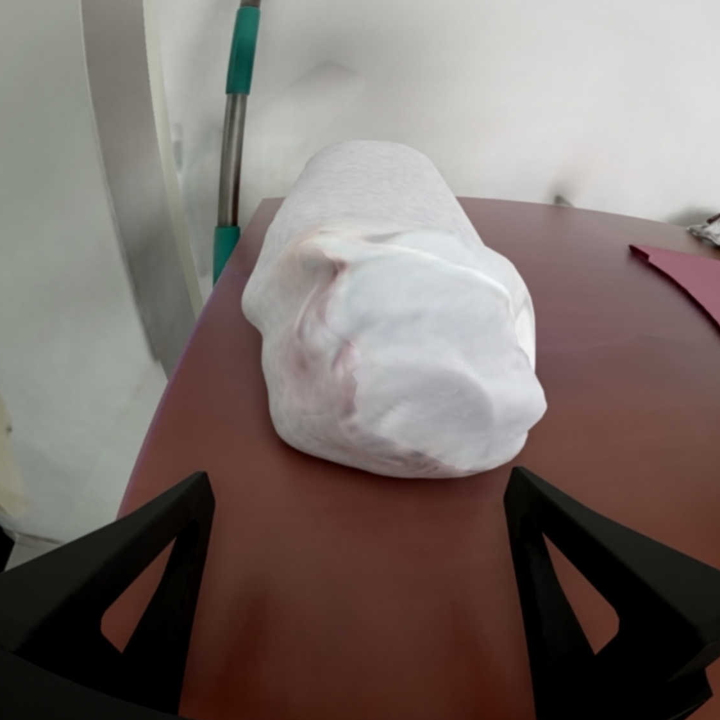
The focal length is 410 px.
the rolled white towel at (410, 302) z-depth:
11.8 centimetres.
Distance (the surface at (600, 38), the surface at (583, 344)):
46.1 centimetres.
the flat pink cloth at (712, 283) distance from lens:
31.4 centimetres.
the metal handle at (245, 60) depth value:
32.3 centimetres.
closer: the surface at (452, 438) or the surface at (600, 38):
The surface at (452, 438).
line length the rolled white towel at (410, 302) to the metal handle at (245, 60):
37.6 centimetres.
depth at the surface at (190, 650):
10.5 centimetres.
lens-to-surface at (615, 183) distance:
48.4 centimetres.
